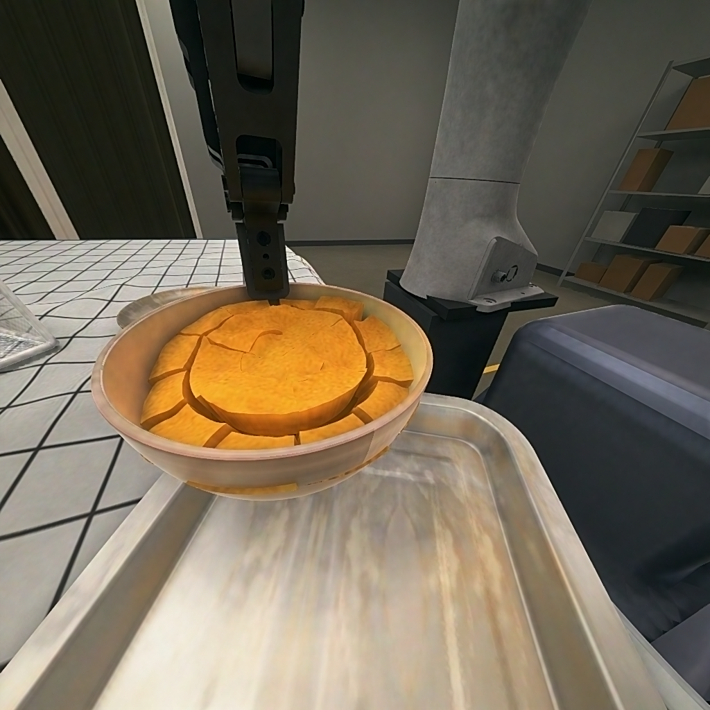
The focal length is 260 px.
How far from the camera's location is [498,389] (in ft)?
1.02

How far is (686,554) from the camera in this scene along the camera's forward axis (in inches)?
7.59

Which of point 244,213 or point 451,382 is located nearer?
point 244,213

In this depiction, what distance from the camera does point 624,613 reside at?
0.22 metres

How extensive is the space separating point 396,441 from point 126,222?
1052 mm

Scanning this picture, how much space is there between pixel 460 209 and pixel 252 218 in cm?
27.8

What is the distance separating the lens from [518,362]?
28.1 centimetres

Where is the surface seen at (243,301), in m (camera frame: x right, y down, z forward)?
(-0.062, -0.029, 0.142)

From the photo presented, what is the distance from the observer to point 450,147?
28.8cm

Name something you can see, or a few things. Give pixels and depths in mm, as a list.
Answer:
- bowl (147, 333): 103 mm

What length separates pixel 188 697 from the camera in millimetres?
79

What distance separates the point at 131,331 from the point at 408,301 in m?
0.34

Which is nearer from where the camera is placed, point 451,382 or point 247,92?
point 247,92

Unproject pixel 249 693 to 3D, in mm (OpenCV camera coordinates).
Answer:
(-33, 105, 80)

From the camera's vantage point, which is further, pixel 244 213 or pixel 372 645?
pixel 244 213

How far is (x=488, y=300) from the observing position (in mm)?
351

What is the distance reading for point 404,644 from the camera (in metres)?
0.09

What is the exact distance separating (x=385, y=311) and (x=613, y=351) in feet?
0.75
